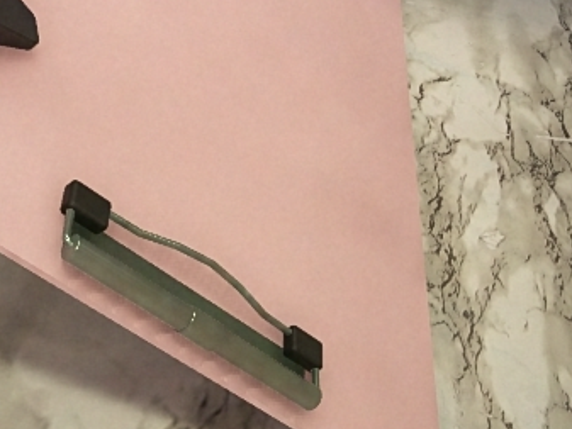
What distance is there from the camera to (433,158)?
46.1 cm

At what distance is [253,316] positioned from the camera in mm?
320

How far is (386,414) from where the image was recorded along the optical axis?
350 millimetres

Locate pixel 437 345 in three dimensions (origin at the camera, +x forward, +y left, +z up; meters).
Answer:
(0.396, -0.053, -0.046)

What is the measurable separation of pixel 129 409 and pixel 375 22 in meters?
0.226

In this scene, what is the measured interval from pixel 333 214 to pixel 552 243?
111mm

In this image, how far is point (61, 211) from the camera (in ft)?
0.905

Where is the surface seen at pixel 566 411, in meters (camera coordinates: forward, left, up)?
(0.394, -0.097, -0.068)

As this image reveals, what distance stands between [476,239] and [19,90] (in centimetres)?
21.3

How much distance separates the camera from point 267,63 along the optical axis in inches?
15.62

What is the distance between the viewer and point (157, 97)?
13.14 inches

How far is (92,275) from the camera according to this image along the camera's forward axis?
27.1 cm

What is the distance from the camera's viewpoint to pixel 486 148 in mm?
475

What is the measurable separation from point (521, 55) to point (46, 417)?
302 mm

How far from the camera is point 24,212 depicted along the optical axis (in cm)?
26.7

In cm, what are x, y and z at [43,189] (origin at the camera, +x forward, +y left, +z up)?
(27.6, 6.2, 0.6)

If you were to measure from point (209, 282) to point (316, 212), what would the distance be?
7.3 centimetres
